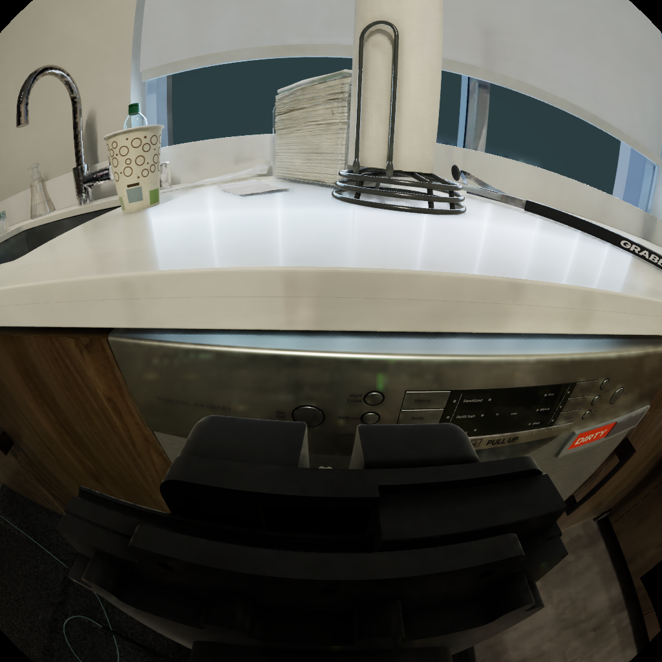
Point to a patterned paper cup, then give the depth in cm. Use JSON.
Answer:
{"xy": [134, 187], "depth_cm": 31.5}

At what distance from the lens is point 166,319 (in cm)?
16.5

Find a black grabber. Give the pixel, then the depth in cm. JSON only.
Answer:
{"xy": [616, 236], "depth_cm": 32.0}

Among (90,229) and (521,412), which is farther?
(90,229)

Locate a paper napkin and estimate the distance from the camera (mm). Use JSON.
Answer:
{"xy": [258, 185], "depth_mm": 452}

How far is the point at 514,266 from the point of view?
0.570ft

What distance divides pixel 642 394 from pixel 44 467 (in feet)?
3.001

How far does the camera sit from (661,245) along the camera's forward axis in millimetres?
685

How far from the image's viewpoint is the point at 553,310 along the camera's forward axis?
0.544ft

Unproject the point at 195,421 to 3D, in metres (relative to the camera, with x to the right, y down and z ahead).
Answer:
(-0.102, 0.069, 0.210)

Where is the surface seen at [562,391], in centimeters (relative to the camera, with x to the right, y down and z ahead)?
(18.1, 4.7, 19.0)

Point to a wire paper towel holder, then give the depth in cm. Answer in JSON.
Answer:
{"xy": [353, 176], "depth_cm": 30.1}

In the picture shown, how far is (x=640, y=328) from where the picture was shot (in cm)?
17.6

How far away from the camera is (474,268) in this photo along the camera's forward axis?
0.534 feet

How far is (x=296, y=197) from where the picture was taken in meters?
0.348

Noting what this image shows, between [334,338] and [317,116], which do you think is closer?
[334,338]

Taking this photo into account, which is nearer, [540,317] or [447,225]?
[540,317]

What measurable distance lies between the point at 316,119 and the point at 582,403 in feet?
1.662

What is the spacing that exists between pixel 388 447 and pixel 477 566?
23 millimetres

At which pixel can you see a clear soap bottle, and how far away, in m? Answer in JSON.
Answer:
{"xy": [42, 197], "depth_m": 0.554}

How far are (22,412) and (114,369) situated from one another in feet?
0.856

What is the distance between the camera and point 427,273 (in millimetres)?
153
